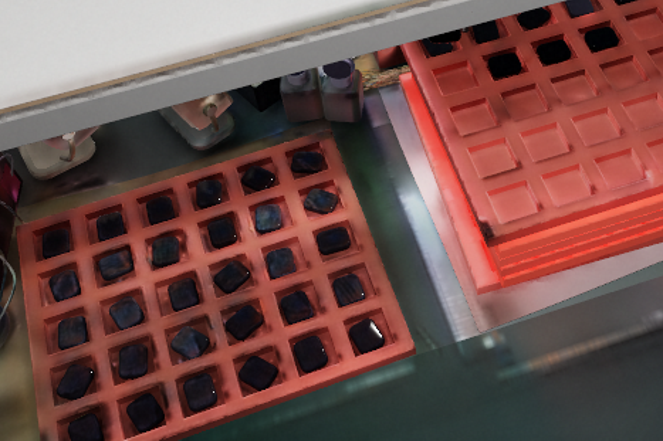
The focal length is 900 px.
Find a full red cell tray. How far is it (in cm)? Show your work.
Position in the image: (328, 322)
Edges: (29, 354), (375, 246)
Span in pixels = sqrt((375 - 29)**2 + (354 - 246)**2) = 362 px
Real span ~ 44.0 cm
Distance = focal length * real span / span in pixels = 900 * 44.0 / 362 = 109.4 cm
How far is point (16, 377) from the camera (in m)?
1.097
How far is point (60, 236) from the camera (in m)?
1.195
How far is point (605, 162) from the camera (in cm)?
111.3
